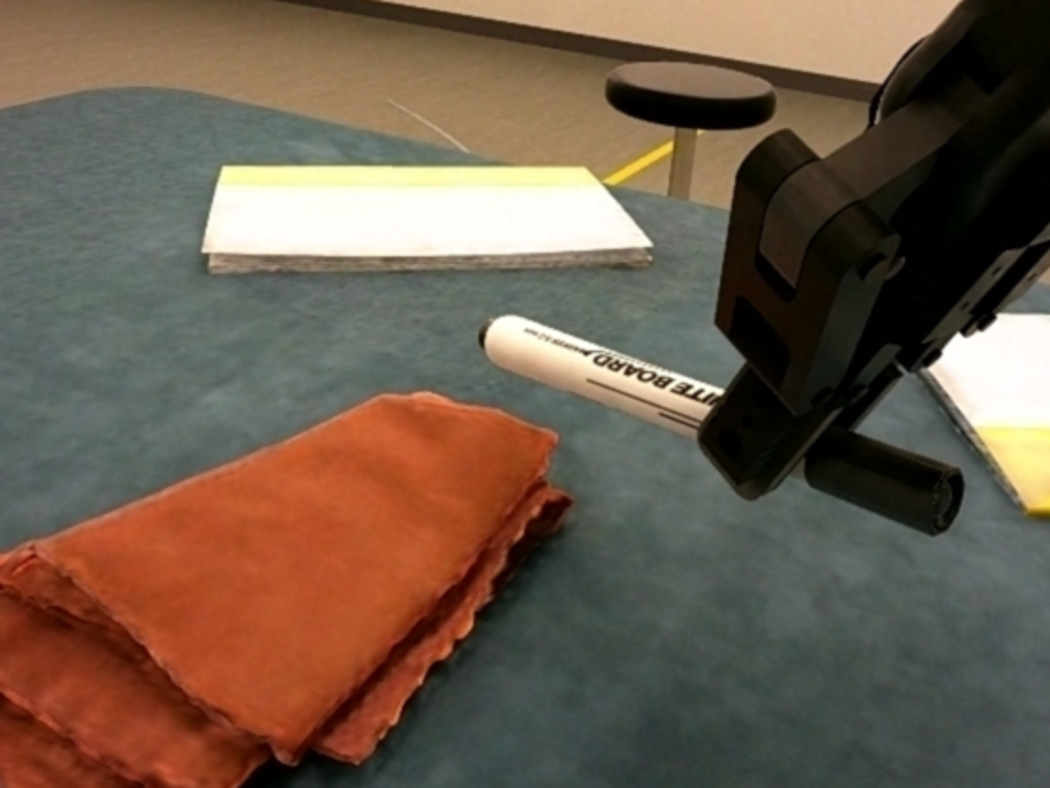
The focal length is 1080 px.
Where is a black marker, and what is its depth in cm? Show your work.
Position in the image: (589, 364)
Edges: (588, 397), (605, 348)
Size in the image = √((605 - 588)² + (397 - 348)²) = 52 px
Actual size ≈ 1.4 cm
Depth = focal length · actual size / size in the image = 1080 · 1.4 / 52 = 29.1 cm
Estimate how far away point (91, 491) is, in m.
0.324
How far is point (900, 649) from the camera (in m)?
0.291
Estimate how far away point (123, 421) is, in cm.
36.1
